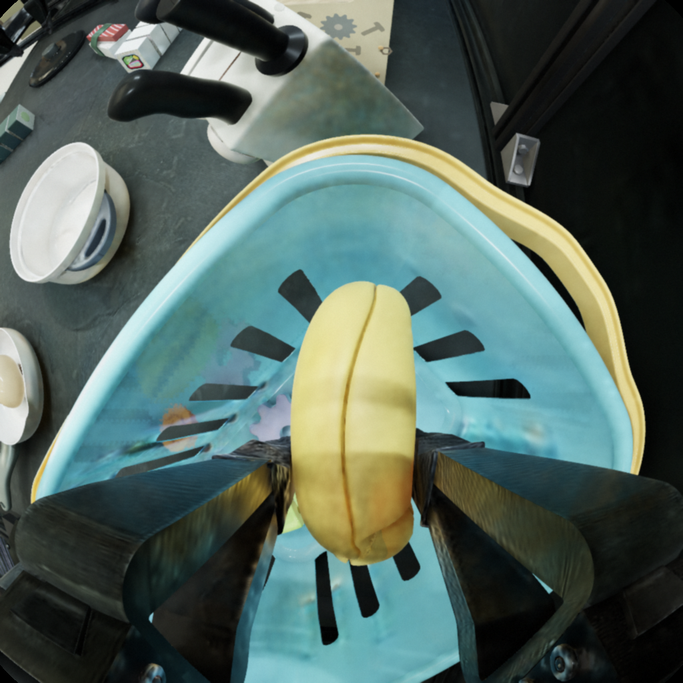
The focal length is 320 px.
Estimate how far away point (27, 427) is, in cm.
18.5
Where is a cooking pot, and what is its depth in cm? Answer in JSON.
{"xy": [58, 243], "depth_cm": 21.3}
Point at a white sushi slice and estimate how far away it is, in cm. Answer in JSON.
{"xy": [161, 45], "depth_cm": 20.3}
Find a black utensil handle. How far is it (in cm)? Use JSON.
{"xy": [202, 16], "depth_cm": 5.1}
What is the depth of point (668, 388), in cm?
8.3
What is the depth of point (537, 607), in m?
0.04
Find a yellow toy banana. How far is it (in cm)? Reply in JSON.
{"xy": [358, 385], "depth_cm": 7.0}
